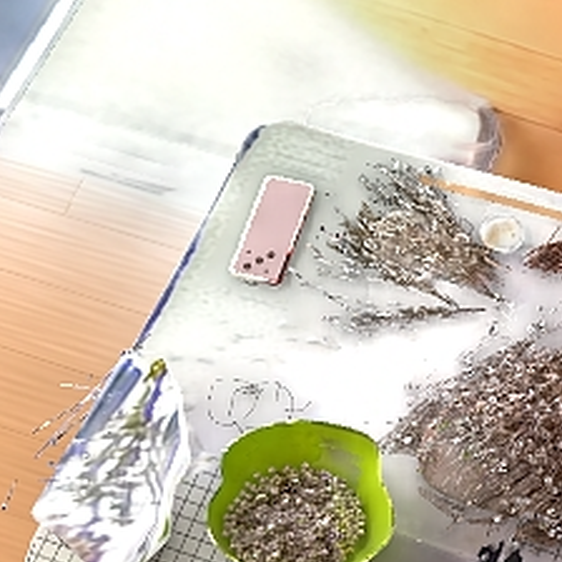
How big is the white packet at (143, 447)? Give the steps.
Actual span ≈ 25.9 cm
Edges: (80, 556), (179, 388)
Apparent span = √((179 − 80)² + (556 − 388)²) = 195 px
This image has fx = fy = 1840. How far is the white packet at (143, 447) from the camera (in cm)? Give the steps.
Distance from the camera = focal length × actual span / apparent span = 1840 × 25.9 / 195 = 244.4 cm
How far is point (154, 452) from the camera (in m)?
2.31
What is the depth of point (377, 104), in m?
3.09
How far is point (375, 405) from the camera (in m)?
2.39
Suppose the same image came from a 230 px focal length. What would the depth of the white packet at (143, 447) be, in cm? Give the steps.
Distance from the camera = focal length × actual span / apparent span = 230 × 25.9 / 195 = 30.5 cm
